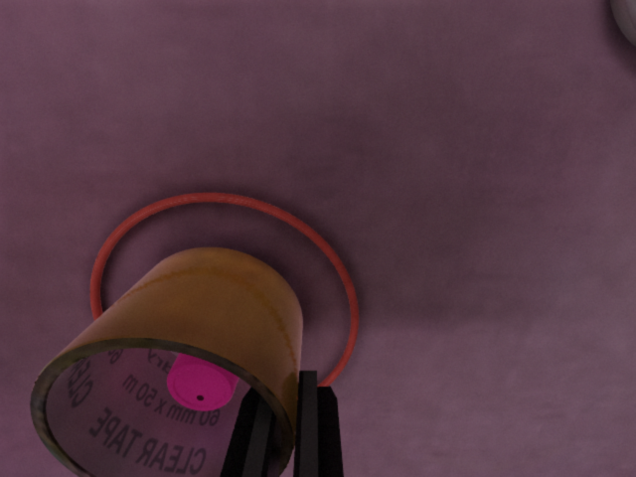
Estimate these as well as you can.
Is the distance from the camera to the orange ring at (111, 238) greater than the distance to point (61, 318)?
No.
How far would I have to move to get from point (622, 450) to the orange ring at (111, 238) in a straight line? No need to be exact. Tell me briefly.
0.35 m
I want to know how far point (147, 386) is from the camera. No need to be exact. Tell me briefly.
Roughly 0.14 m.
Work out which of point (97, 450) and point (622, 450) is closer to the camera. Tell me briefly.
Point (97, 450), by the look of it.
